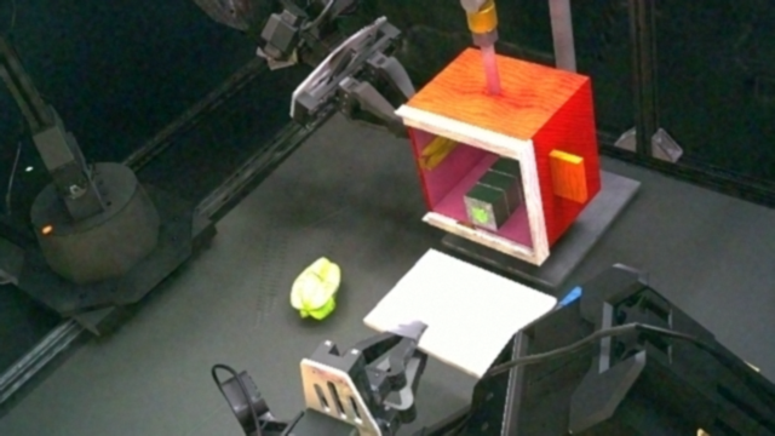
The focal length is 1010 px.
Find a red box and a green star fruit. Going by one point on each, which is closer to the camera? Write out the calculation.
Red box: pixel (569, 195), depth ≈ 95.2 cm
Green star fruit: pixel (317, 291), depth ≈ 106.0 cm
Compare the depths: 95.2 < 106.0
Closer: red box
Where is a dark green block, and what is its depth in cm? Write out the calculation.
Pixel: (503, 179)
Edge pixels: (486, 171), (520, 205)
Span in the image = √((520 − 486)² + (205 − 171)²) = 48 px
Actual span ≈ 4.9 cm
Depth = focal length × actual span / span in the image = 1010 × 4.9 / 48 = 103.1 cm
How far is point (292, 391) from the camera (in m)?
1.015
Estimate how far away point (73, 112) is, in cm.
129.3
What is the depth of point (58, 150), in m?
1.053
